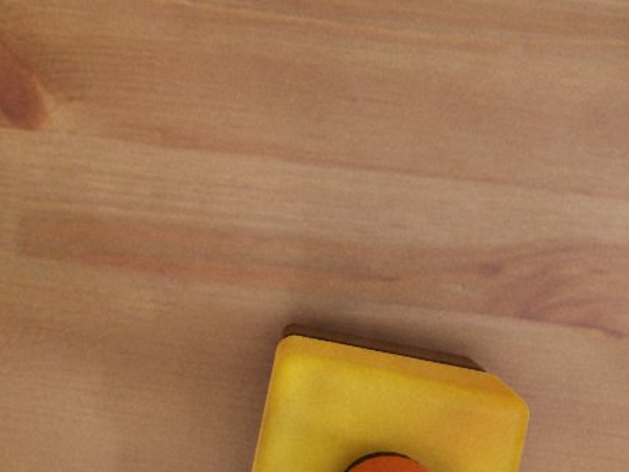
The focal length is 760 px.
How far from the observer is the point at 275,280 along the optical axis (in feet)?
0.93

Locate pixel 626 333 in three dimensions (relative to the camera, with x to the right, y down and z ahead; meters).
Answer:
(0.113, 0.035, 0.286)

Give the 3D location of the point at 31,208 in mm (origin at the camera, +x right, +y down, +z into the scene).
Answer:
(-106, -10, 280)

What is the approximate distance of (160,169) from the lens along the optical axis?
280mm

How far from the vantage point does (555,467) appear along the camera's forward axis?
0.944 feet

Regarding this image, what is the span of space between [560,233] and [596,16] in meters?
0.08

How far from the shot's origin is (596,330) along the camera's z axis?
28.6 cm

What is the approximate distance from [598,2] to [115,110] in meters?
0.18

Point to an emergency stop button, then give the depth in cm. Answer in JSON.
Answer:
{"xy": [403, 446], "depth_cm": 21.9}

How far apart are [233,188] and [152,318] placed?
57 mm

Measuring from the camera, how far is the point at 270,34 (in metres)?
0.28

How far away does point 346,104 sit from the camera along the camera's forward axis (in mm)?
280

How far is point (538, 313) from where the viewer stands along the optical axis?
28.5 centimetres

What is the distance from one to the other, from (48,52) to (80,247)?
0.07 m

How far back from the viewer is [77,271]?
0.923ft
